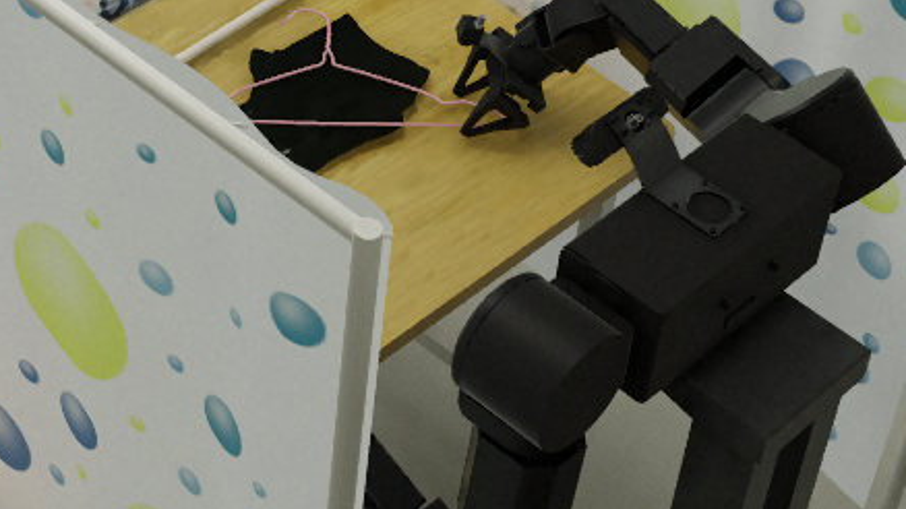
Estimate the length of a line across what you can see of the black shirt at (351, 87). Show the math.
Actual size ≈ 19.3 cm
Opposite edges: (252, 86), (411, 89)
Size in the image = √((411 − 252)² + (89 − 86)²) = 159 px
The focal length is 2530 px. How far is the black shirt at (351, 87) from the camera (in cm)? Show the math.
Depth = focal length × actual size ÷ size in the image = 2530 × 19.3 ÷ 159 = 307.1 cm
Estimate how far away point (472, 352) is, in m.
2.143
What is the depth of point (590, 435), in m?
3.649
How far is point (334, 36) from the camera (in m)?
3.115
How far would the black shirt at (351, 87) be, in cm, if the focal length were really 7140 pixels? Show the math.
Depth = focal length × actual size ÷ size in the image = 7140 × 19.3 ÷ 159 = 866.7 cm
